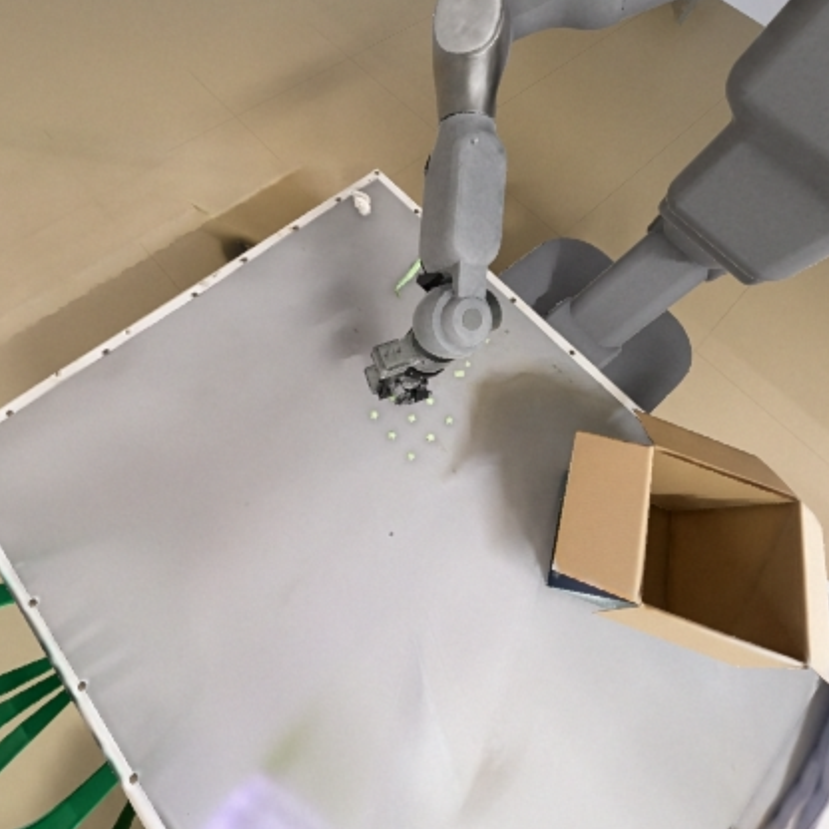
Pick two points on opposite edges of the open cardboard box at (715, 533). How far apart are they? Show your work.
True size: about 29.3 cm
Opposite edges: (674, 643), (746, 452)
Apparent size = sqrt((746 - 674)^2 + (643 - 452)^2) = 204 px
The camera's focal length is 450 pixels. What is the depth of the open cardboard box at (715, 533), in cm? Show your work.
Distance = focal length * true size / apparent size = 450 * 29.3 / 204 = 64.6 cm
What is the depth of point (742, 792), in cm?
67.0
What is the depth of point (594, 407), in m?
0.885
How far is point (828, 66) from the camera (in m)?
0.462
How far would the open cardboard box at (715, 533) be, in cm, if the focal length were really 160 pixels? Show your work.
Distance = focal length * true size / apparent size = 160 * 29.3 / 204 = 23.0 cm
